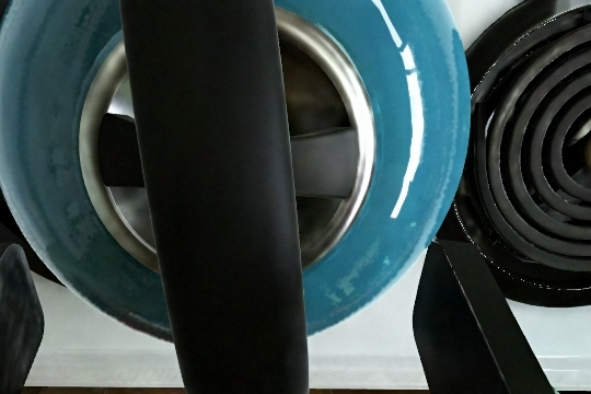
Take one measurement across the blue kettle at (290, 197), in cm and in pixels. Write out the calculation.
Physical size ~ 16.4 cm
Endpoints: (4, 197), (454, 197)
Apparent size = 454 - 4 = 450 px
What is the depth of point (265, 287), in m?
0.09
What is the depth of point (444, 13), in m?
0.18
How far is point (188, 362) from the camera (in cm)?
10.4
